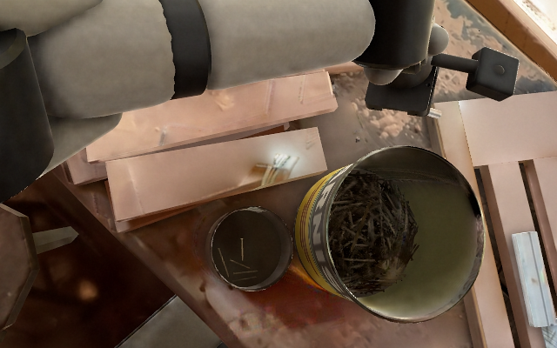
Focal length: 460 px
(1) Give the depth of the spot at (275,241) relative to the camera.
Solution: 58.6 cm
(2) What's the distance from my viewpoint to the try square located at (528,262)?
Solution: 57.6 cm
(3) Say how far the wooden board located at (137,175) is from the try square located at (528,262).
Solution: 48.8 cm
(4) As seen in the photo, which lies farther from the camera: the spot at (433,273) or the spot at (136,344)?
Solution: the spot at (136,344)
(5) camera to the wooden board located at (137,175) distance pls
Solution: 52.6 cm
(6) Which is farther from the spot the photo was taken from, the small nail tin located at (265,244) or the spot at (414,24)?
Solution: the small nail tin located at (265,244)
